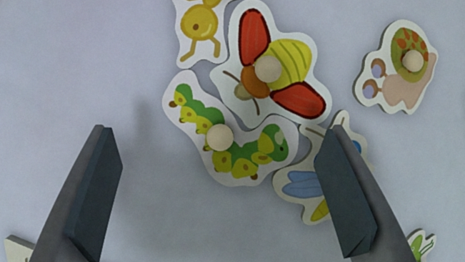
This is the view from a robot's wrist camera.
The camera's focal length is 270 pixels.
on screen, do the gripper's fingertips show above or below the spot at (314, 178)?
Above.
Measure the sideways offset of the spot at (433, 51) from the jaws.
14.1 centimetres to the right.
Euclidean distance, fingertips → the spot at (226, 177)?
4.0 centimetres.
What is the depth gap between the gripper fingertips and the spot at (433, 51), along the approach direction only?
5.3 centimetres.
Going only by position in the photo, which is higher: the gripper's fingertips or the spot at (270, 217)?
The gripper's fingertips.
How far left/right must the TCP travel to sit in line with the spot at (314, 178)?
5.3 centimetres to the right.
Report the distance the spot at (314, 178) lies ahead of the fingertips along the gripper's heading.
1.5 centimetres.
